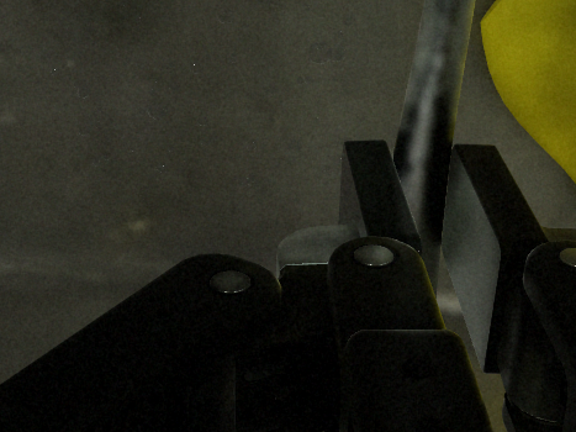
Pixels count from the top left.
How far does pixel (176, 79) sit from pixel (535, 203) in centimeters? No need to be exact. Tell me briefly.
They're about 11 cm apart.
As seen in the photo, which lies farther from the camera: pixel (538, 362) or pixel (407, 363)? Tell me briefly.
Farther: pixel (538, 362)
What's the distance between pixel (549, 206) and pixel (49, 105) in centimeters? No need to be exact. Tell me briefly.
~14 cm
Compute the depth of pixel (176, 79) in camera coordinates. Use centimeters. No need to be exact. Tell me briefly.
28 cm or so.
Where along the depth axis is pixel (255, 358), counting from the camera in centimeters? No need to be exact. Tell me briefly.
Its depth is about 12 cm.
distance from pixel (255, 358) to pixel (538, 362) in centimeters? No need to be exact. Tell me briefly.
My estimate is 4 cm.
